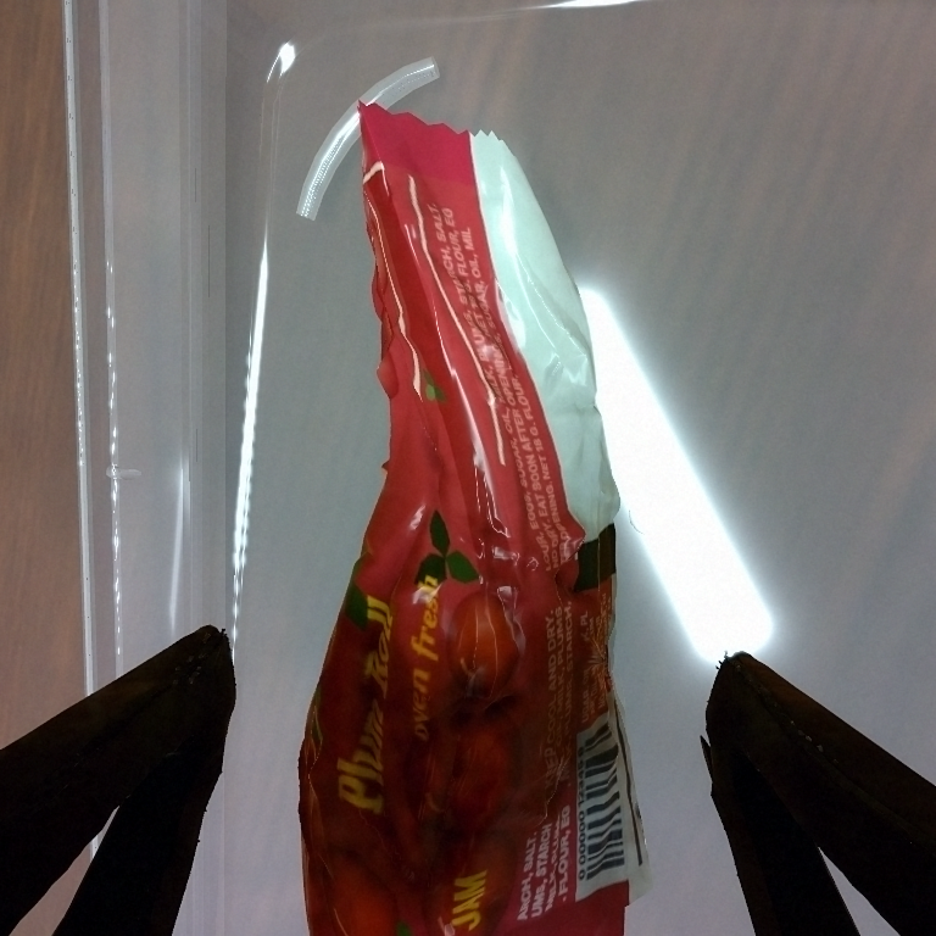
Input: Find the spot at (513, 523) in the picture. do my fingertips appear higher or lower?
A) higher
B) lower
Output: B
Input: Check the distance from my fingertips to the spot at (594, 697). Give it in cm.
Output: 2.5 cm
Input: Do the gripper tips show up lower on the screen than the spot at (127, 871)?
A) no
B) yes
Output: A
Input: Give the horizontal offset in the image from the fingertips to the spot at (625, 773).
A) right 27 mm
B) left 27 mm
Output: A
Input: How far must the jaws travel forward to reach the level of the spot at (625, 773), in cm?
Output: 0.6 cm
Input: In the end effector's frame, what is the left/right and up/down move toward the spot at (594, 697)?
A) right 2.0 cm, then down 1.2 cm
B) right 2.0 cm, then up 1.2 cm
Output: A
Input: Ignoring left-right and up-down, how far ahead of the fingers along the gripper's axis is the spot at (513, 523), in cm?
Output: 0.7 cm
